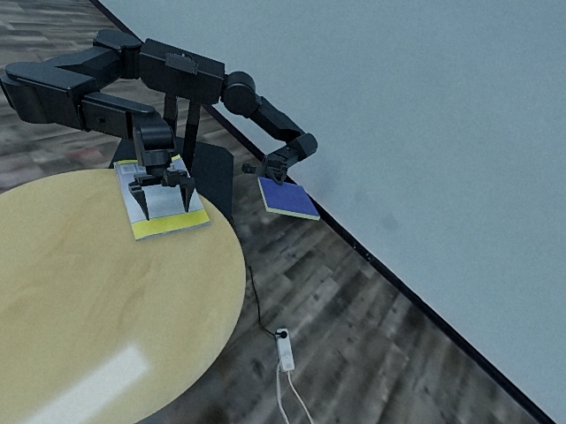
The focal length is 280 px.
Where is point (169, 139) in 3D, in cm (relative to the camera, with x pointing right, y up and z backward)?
(-24.4, 15.7, -59.6)

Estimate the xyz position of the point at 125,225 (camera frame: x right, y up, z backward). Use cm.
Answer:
(-38.9, -3.4, -68.4)

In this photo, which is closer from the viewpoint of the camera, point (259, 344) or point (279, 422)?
point (279, 422)

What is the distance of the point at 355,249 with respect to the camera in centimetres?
192.6

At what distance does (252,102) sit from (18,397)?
0.950 m

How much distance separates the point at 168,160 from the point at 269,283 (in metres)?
1.079

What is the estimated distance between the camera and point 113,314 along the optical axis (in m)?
0.561

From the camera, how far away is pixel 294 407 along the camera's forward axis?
3.964 feet

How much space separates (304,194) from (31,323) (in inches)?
26.35

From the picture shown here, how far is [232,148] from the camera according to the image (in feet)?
7.063

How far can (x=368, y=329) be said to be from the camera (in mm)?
1579

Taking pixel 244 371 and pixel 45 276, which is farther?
pixel 244 371

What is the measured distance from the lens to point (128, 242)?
26.03 inches

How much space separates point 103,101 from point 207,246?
40.3cm

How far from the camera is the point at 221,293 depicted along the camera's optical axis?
665 millimetres

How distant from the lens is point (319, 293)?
1.615 meters

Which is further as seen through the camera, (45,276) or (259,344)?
(259,344)
